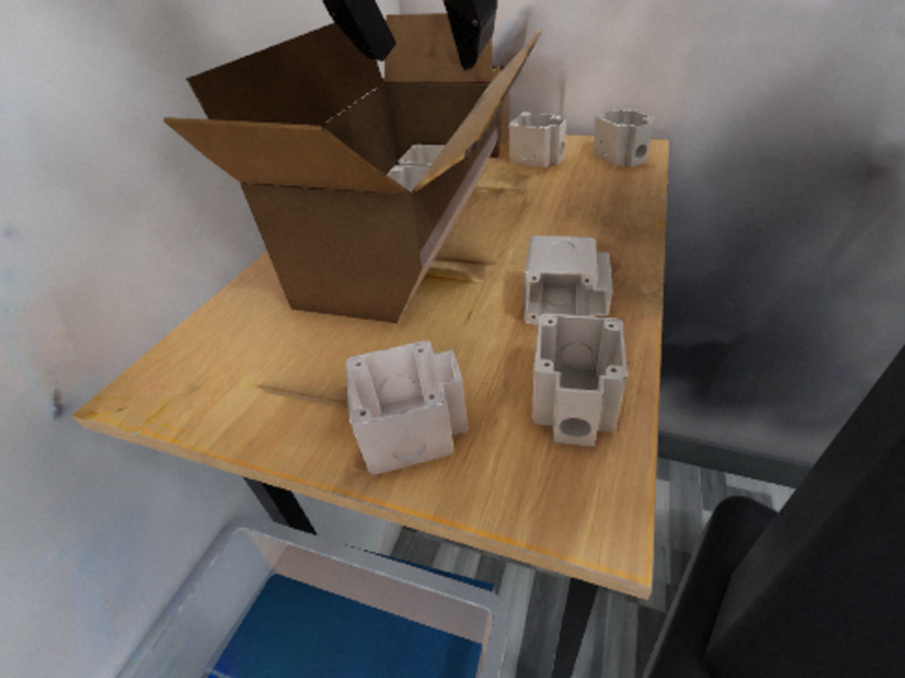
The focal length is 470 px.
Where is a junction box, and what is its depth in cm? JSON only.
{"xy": [577, 352], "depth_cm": 34.1}
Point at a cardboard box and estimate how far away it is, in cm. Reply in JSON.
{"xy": [363, 238], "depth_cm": 35.6}
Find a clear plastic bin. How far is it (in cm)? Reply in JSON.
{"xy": [259, 550], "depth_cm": 55.8}
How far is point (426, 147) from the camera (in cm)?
57.4
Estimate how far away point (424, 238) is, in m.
0.358
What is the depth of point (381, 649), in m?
0.533
